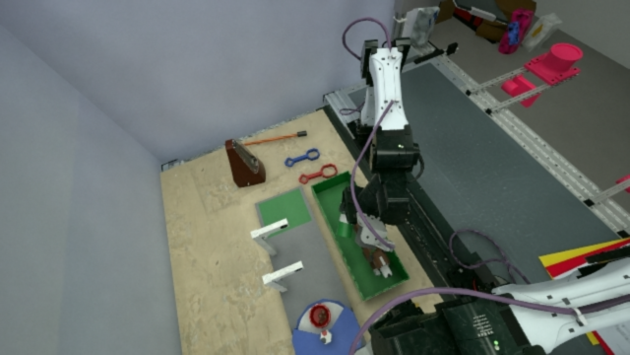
From where the camera stands, is the red ring connector at [331, 165] or the base board at [302, 280] closer?
Answer: base board
How far is the brown wooden metronome at [244, 180] from where the picture was taken? In centimetres, please. No need to be exact. Leave out the unit.
Answer: 89
Between the surface at [317, 121] and the surface at [513, 348], which is further from where the shot was taken?
Answer: surface at [317, 121]
